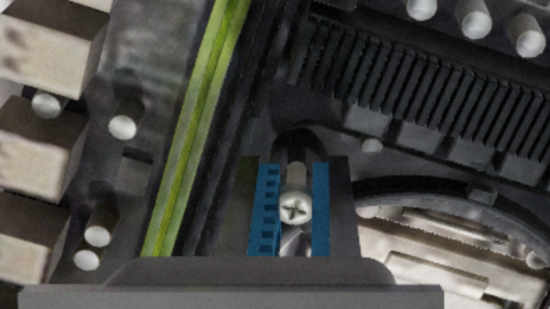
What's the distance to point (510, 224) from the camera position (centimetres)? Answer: About 18.2 centimetres from the camera.
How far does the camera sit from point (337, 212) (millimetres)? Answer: Roughly 145 millimetres.
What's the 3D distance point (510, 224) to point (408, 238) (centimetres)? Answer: It's about 2.3 centimetres.
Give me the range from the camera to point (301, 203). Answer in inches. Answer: Looks like 6.4 inches.
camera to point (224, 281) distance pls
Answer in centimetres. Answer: Maybe 6.3 centimetres.
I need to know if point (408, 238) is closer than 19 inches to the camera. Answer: Yes
